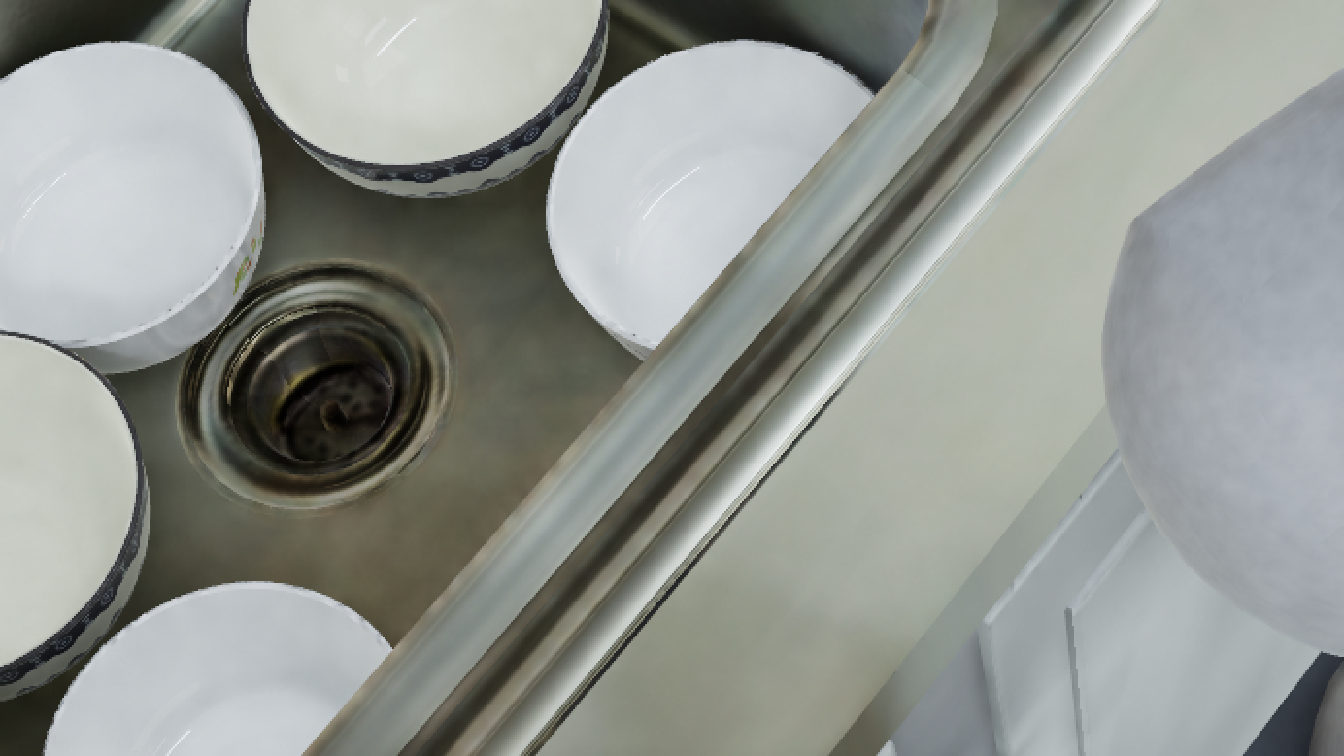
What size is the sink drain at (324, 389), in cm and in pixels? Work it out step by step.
Actual size ~ 7.6 cm
Edge pixels: (237, 434), (402, 351)
Size in pixels = sqrt((402 - 237)**2 + (434 - 351)**2) = 185 px
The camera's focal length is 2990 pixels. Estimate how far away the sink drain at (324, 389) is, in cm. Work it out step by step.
Depth = focal length * actual size / size in pixels = 2990 * 7.6 / 185 = 122.8 cm
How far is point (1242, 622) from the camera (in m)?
1.317
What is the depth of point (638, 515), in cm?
96.2
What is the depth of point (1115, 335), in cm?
56.0
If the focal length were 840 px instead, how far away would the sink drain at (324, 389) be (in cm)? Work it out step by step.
Depth = focal length * actual size / size in pixels = 840 * 7.6 / 185 = 34.5 cm
